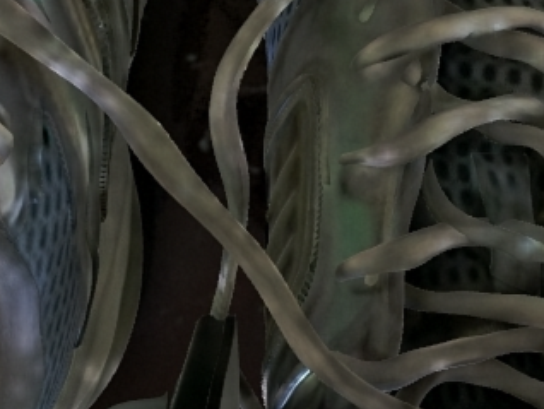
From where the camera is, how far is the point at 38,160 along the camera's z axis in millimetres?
116

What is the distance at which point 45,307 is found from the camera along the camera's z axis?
0.438 feet

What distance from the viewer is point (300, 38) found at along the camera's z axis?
14.7cm

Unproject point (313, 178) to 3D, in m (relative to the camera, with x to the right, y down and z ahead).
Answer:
(0.007, -0.004, 0.138)

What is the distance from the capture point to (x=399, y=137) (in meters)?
0.127

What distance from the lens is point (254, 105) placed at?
0.698 ft

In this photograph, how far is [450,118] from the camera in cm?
12.6

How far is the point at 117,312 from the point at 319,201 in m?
0.087

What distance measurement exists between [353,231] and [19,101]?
5.3cm

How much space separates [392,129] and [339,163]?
1.1cm

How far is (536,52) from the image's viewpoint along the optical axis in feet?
0.434

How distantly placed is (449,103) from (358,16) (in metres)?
0.022

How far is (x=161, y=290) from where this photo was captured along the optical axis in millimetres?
228

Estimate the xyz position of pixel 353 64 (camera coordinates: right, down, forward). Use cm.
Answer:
(1.4, -2.3, 13.5)

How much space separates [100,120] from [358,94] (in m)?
0.043

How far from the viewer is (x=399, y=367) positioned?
116mm

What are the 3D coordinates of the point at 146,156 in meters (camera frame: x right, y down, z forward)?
(-0.017, -0.007, 0.112)
